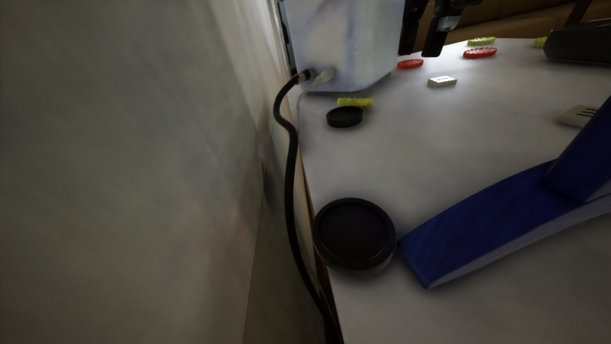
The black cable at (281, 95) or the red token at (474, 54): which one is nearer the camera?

the black cable

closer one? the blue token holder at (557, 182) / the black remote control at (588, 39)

the blue token holder

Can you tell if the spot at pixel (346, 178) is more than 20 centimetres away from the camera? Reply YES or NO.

NO

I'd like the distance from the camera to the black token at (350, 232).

7 centimetres

